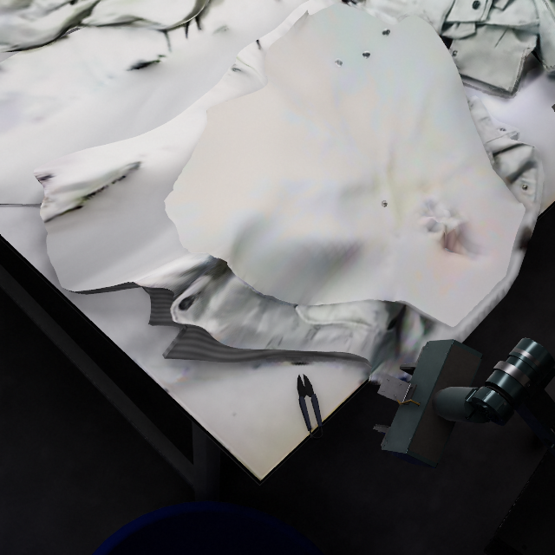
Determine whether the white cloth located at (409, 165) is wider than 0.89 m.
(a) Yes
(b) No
(b)
